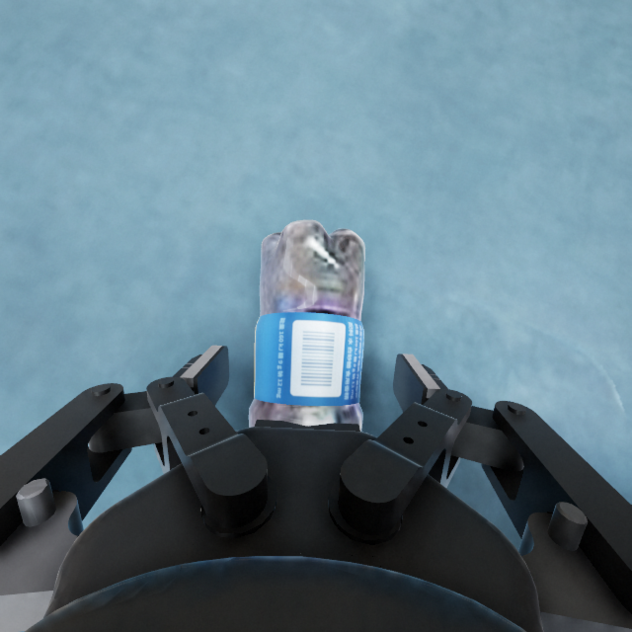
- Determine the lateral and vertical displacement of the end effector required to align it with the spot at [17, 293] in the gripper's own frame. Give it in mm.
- 194 mm to the left, then 29 mm up
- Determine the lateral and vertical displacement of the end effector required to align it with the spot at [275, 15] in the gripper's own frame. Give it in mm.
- 33 mm to the left, then 238 mm up
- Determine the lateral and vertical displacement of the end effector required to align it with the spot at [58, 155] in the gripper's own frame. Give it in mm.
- 184 mm to the left, then 121 mm up
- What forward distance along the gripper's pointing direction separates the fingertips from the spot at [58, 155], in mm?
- about 85 mm
